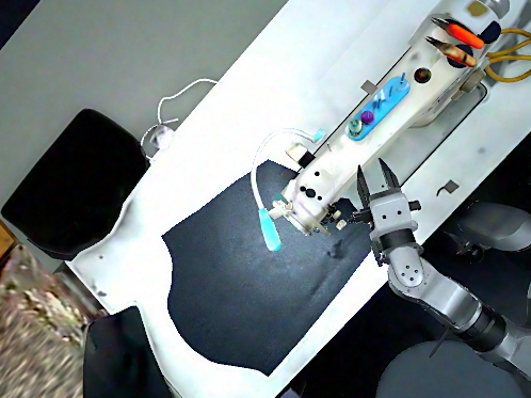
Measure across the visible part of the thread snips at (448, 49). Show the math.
Physical size ≈ 9.3 cm
Edges: (424, 37), (476, 63)
Size in the image = √((476 − 424)² + (63 − 37)²) = 58 px
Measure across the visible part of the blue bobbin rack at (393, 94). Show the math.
Physical size ≈ 13.5 cm
Edges: (348, 137), (405, 80)
Size in the image = √((405 − 348)² + (137 − 80)²) = 81 px
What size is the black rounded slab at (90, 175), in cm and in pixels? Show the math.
Physical size ≈ 35.0 cm
Edges: (35, 245), (126, 130)
Size in the image = √((126 − 35)² + (245 − 130)²) = 147 px
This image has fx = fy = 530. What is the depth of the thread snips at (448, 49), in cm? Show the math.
Distance from the camera = focal length × physical size ÷ size in the image = 530 × 9.3 ÷ 58 = 85.0 cm
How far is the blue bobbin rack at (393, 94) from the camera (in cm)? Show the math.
Distance from the camera = focal length × physical size ÷ size in the image = 530 × 13.5 ÷ 81 = 88.3 cm
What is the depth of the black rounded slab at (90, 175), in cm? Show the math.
Distance from the camera = focal length × physical size ÷ size in the image = 530 × 35.0 ÷ 147 = 126.2 cm
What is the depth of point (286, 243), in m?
1.163
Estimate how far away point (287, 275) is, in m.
1.153
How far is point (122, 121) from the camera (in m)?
1.322
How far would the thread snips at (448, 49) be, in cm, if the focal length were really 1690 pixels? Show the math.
Distance from the camera = focal length × physical size ÷ size in the image = 1690 × 9.3 ÷ 58 = 271.0 cm
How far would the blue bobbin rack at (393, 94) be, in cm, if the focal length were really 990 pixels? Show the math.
Distance from the camera = focal length × physical size ÷ size in the image = 990 × 13.5 ÷ 81 = 165.0 cm
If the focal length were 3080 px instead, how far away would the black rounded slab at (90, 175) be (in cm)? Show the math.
Distance from the camera = focal length × physical size ÷ size in the image = 3080 × 35.0 ÷ 147 = 733.3 cm
